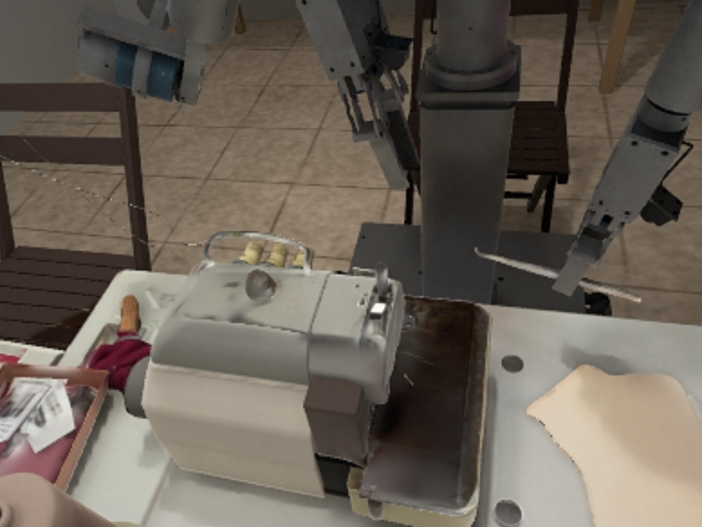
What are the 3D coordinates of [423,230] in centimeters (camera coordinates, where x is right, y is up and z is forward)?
(13.3, 6.1, 106.3)

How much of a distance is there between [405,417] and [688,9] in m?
0.397

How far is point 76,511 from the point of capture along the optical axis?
332 millimetres

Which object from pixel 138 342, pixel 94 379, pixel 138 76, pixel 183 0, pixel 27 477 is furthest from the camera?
pixel 138 342

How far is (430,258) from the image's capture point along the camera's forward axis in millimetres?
1106

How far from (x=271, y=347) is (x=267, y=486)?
0.207 m

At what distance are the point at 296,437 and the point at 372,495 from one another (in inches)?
3.37

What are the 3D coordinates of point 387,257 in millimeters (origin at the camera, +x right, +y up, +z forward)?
(89, 15, 1452)

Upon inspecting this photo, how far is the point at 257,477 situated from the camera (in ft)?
1.936

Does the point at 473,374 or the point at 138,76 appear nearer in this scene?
the point at 473,374

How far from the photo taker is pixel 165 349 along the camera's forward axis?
51.5 cm

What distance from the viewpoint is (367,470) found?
1.688 ft

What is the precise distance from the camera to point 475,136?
0.894m

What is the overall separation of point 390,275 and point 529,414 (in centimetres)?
78.9

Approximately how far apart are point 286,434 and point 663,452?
0.389 metres

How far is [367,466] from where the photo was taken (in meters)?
0.505

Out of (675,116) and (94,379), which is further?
(94,379)

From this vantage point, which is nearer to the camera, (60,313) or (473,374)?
(473,374)

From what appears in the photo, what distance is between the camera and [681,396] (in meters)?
0.635

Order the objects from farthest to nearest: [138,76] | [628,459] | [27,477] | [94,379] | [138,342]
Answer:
[138,342], [94,379], [138,76], [628,459], [27,477]

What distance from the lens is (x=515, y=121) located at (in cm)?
157.5

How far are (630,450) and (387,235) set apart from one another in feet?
3.180

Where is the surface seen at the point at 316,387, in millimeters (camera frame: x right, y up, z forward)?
(-30, -107, 479)
